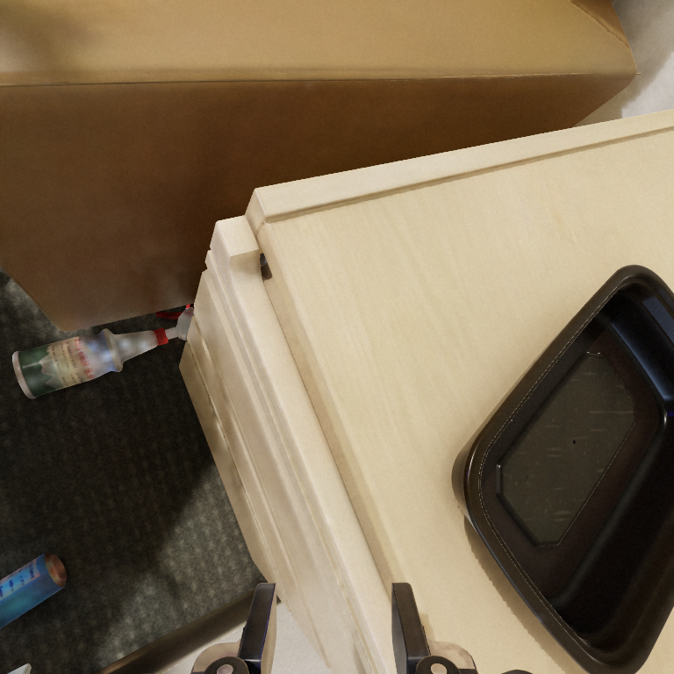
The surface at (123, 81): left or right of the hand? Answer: left
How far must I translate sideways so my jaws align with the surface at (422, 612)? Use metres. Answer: right: 0.046m
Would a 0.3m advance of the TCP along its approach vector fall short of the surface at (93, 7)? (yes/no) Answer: no
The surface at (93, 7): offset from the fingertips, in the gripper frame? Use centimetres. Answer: left: 14.5cm; up: 29.3cm; forward: 10.9cm
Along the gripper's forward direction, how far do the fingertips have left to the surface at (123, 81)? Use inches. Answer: 4.4in
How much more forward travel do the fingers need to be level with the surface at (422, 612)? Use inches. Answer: 2.7in
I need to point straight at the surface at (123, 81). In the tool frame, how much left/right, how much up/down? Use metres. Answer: left: 0.129m; up: 0.251m
